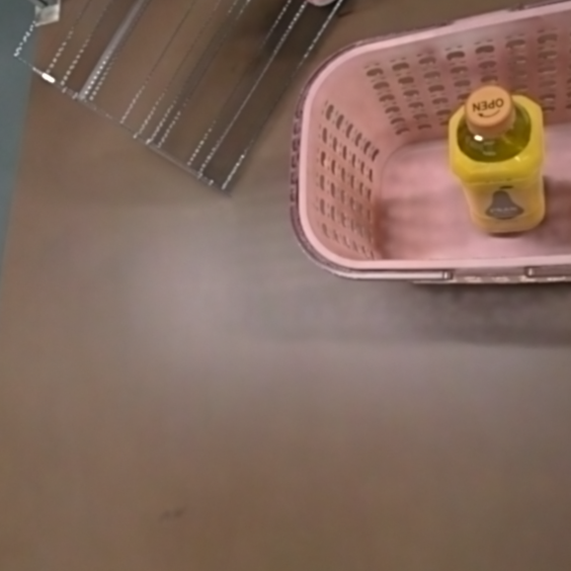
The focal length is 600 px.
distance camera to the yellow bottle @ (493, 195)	493mm
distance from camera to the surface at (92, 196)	809mm
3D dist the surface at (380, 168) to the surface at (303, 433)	289mm
